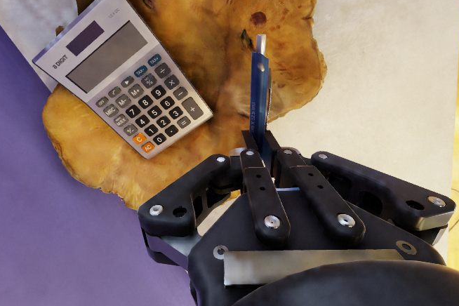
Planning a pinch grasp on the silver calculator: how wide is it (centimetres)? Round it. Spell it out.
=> Ten centimetres
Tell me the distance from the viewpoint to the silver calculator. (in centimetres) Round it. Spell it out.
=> Nineteen centimetres
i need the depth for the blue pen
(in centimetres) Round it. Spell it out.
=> Fourteen centimetres
